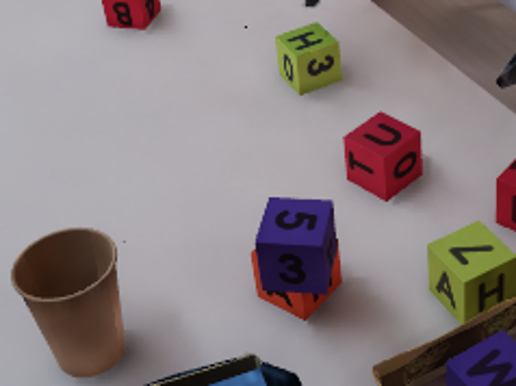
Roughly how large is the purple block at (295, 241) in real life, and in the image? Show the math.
True size ≈ 6.9 cm
Edges: (293, 292), (298, 199)
Size in pixels = √((298 − 293)² + (292 − 199)²) = 93 px
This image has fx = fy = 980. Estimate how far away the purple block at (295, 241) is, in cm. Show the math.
Depth = focal length × true size ÷ size in pixels = 980 × 6.9 ÷ 93 = 72.7 cm
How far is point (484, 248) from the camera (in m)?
0.759
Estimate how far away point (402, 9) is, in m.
2.685
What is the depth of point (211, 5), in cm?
122.1
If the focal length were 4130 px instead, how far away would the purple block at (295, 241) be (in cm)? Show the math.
Depth = focal length × true size ÷ size in pixels = 4130 × 6.9 ÷ 93 = 306.4 cm
